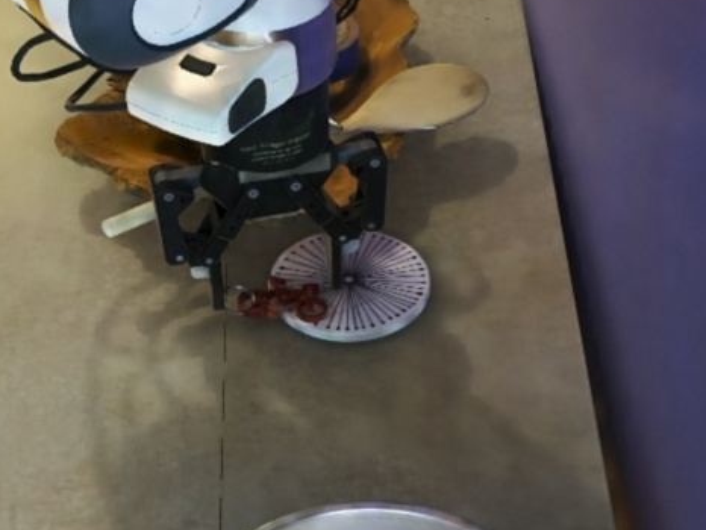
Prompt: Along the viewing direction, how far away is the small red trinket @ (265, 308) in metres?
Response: ~1.202 m

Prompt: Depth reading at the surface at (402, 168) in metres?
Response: ~1.328 m

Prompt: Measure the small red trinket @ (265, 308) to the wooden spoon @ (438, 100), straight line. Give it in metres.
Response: ~0.209 m

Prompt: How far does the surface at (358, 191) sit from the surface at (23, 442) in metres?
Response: ~0.254 m

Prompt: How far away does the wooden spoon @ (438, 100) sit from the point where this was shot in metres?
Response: ~1.308 m

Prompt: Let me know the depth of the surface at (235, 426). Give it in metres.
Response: ~1.140 m

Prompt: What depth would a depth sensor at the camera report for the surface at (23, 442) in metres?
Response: ~1.133 m

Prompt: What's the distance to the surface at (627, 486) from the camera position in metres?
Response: ~1.141 m

